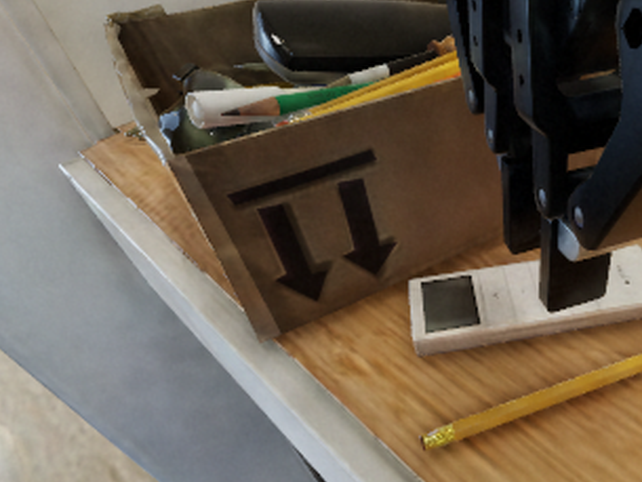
Comparing the spot at column 419, row 360 with the yellow pencil at pixel column 537, row 400, the nearer to the camera is the yellow pencil at pixel column 537, row 400.
Of the spot at column 222, row 283 and the spot at column 626, row 443, nearest the camera position is the spot at column 626, row 443.
The vector from the yellow pencil at pixel column 537, row 400 to the spot at column 636, row 15 has a length of 16.7 centimeters.
The spot at column 594, row 400 appears at a camera distance of 18.7 centimeters.
Measured point to point, the spot at column 626, row 443 and the spot at column 222, row 283 are 23.6 centimeters apart.
